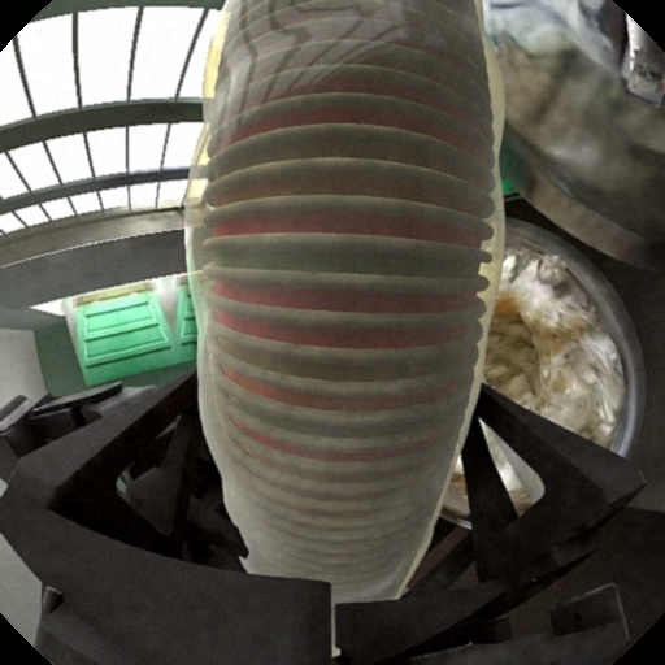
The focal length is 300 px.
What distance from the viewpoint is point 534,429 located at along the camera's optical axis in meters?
0.063

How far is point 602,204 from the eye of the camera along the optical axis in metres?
0.141

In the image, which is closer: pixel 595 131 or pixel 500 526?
pixel 500 526

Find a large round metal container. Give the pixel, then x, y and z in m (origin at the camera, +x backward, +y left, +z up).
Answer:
(630, 433), at (-0.160, -0.265, -0.089)

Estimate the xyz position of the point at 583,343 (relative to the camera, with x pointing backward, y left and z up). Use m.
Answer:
(-0.215, -0.239, -0.011)

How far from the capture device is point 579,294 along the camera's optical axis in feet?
0.641

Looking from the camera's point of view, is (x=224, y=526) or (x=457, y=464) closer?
(x=224, y=526)

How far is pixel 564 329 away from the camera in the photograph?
214 millimetres

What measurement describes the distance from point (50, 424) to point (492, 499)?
367mm

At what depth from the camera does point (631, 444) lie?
0.159 meters

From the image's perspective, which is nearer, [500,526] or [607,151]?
[500,526]

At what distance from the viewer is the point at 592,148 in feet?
0.404

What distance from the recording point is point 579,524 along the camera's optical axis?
4.0cm

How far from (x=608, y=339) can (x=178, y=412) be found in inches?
11.95

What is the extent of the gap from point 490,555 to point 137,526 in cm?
10.7

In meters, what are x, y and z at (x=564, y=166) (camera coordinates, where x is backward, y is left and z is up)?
(-0.149, -0.170, 0.121)

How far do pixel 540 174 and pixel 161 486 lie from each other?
29.7 centimetres

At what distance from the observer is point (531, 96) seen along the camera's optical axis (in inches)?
5.39
